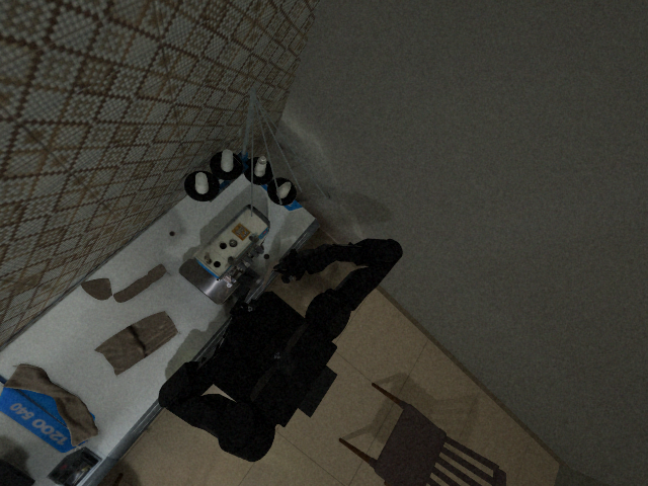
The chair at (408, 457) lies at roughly 1717 millimetres from the camera.
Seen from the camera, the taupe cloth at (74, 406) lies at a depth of 1041 millimetres.
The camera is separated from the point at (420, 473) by 1718 millimetres.
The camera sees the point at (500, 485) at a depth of 1471 millimetres.
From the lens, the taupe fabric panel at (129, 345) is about 1134 millimetres away.
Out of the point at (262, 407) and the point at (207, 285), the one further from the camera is the point at (207, 285).
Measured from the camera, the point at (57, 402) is 1031 millimetres away.
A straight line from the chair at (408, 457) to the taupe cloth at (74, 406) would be 1649 millimetres long.
